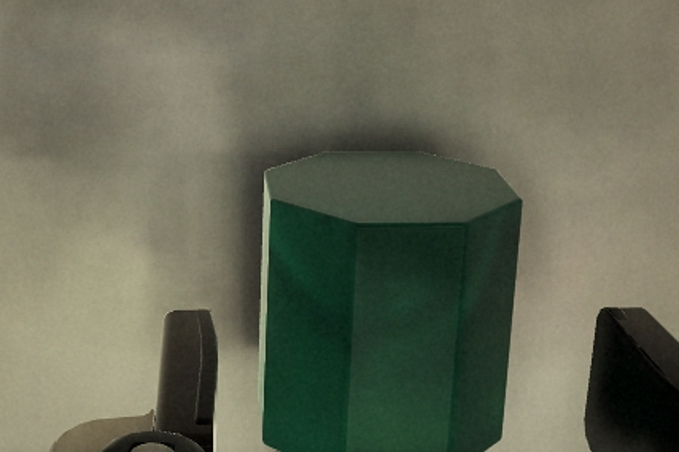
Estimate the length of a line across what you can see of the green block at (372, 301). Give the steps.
Actual span ≈ 3.7 cm
Endpoints: (261, 298), (513, 306)
Apparent span = sqrt((513 - 261)^2 + (306 - 298)^2) = 252 px
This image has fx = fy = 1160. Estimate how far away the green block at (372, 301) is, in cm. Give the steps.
Depth = focal length * actual span / apparent span = 1160 * 3.7 / 252 = 17.0 cm
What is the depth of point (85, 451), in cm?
12.9
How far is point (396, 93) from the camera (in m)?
0.19
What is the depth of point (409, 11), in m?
0.19
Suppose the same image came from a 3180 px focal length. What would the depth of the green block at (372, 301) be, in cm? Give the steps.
Depth = focal length * actual span / apparent span = 3180 * 3.7 / 252 = 46.7 cm
